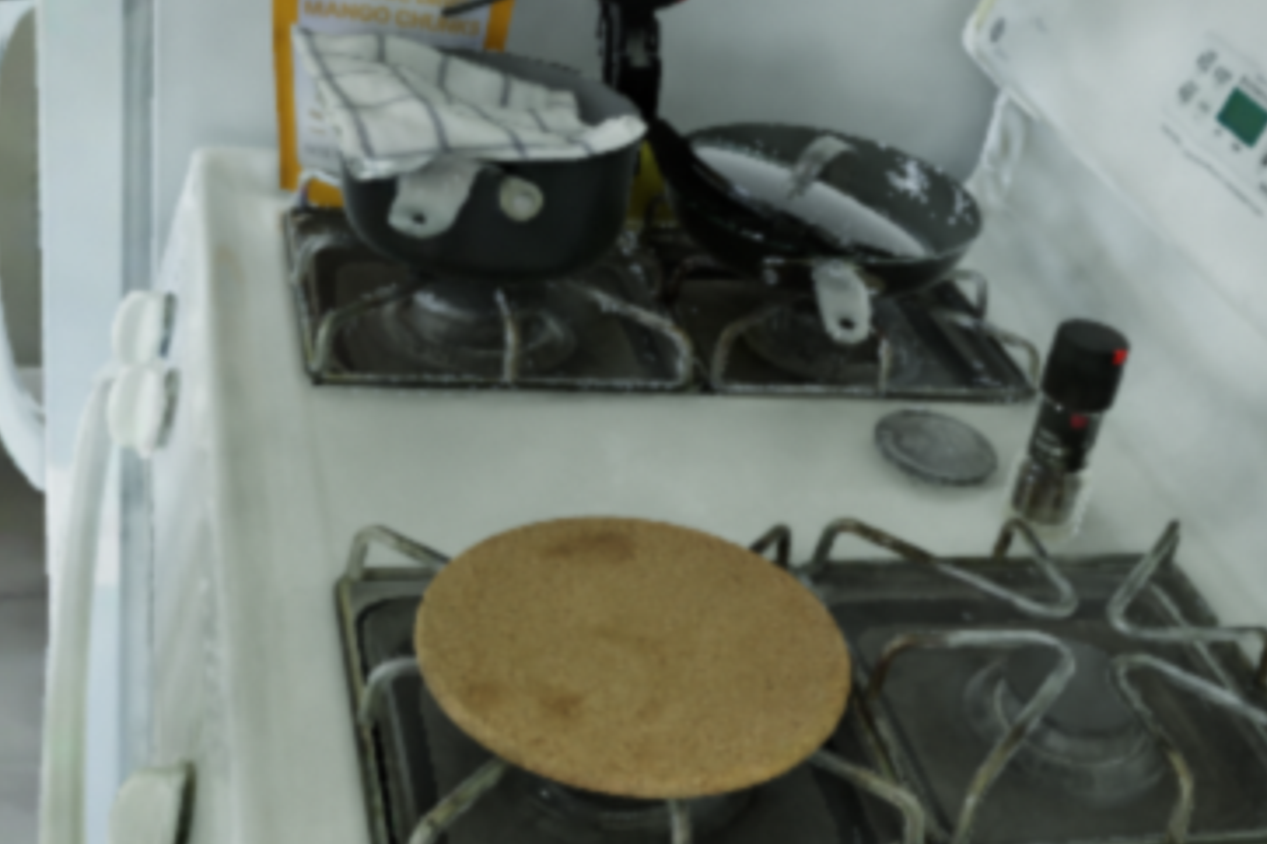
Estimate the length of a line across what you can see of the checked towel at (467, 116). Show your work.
Real size ≈ 16.9 cm
Opposite edges: (318, 100), (639, 135)
Apparent size = √((639 - 318)² + (135 - 100)²) = 323 px
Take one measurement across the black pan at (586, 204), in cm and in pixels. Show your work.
Real size ≈ 15.3 cm
Opposite edges: (350, 221), (625, 208)
Apparent size = √((625 - 350)² + (221 - 208)²) = 275 px
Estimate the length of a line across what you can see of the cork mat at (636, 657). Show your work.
Real size ≈ 17.8 cm
Opposite edges: (417, 630), (850, 684)
Apparent size = √((850 - 417)² + (684 - 630)²) = 436 px
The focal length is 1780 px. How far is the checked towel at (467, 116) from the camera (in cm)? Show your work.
Distance = focal length × real size / apparent size = 1780 × 16.9 / 323 = 93.1 cm
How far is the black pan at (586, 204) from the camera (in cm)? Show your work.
Distance = focal length × real size / apparent size = 1780 × 15.3 / 275 = 99.0 cm
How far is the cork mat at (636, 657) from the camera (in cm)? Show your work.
Distance = focal length × real size / apparent size = 1780 × 17.8 / 436 = 72.7 cm
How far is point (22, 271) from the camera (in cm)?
233.8
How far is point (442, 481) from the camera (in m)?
0.900
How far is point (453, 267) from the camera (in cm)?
98.5
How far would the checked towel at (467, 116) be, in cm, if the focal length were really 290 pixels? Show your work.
Distance = focal length × real size / apparent size = 290 × 16.9 / 323 = 15.2 cm
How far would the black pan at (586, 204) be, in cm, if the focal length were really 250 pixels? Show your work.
Distance = focal length × real size / apparent size = 250 × 15.3 / 275 = 13.9 cm
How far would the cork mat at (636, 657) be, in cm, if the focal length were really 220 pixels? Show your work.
Distance = focal length × real size / apparent size = 220 × 17.8 / 436 = 9.0 cm
